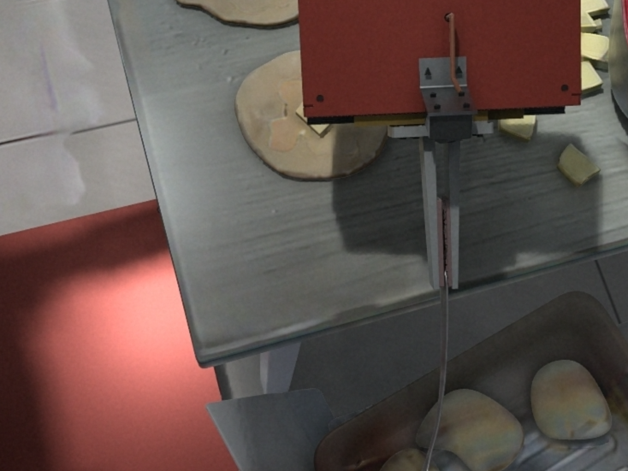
depth of the yellow cheese cube located at (581, 173) = 0.60 m
line length point (84, 261) to the yellow cheese cube located at (581, 173) = 0.86 m
distance from camera to point (82, 96) = 1.65 m
camera range gap point (40, 224) over point (101, 320) = 0.32 m
point (164, 405) vs point (626, 435) depth delta = 0.41 m
point (84, 261) camera depth = 1.27 m
